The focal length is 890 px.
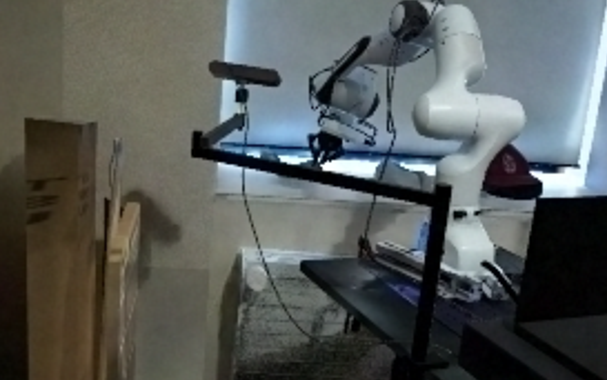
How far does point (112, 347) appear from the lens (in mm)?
2163

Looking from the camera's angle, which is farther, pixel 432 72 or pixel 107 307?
pixel 432 72

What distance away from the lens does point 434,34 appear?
7.099 ft

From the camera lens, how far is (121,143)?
214.0 cm

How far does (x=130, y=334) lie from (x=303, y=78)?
1021mm

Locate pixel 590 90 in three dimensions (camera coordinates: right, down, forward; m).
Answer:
(0.936, -0.326, 3.042)

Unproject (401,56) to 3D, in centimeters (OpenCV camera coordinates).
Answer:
(25.5, -35.0, 240.2)

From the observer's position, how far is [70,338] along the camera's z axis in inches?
92.80

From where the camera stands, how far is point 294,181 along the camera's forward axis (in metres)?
2.744

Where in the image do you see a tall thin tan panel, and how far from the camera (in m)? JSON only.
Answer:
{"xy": [123, 305], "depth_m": 2.210}

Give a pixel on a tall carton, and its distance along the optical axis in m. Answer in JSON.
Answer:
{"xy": [54, 376], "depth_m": 2.392}

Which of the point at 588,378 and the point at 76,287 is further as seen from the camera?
the point at 76,287

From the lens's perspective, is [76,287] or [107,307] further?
[76,287]

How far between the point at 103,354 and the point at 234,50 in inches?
44.23

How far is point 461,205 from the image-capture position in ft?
6.802

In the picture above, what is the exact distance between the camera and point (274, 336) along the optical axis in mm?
2602

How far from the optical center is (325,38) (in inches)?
113.66

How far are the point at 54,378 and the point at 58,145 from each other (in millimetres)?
661

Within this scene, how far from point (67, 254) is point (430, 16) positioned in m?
1.088
